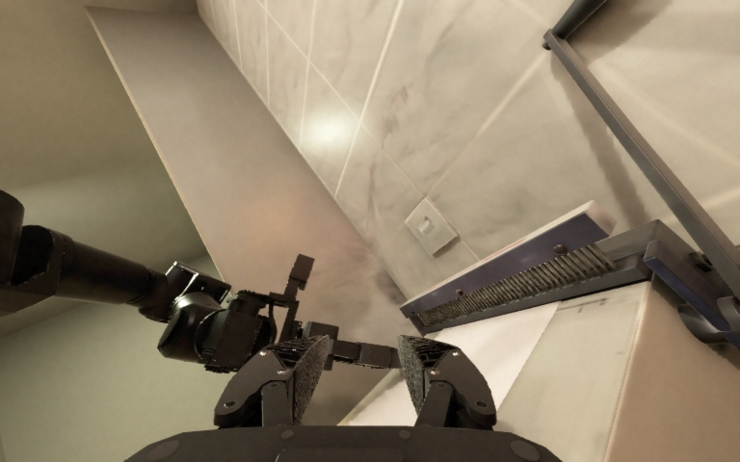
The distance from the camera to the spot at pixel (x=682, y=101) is twenty-five centimetres.
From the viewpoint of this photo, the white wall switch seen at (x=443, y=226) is fifty-five centimetres away.
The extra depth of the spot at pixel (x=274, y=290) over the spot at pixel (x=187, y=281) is seventeen centimetres.
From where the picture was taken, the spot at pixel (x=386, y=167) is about sixty-three centimetres away.
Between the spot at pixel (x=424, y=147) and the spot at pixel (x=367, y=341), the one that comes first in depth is the spot at pixel (x=424, y=147).
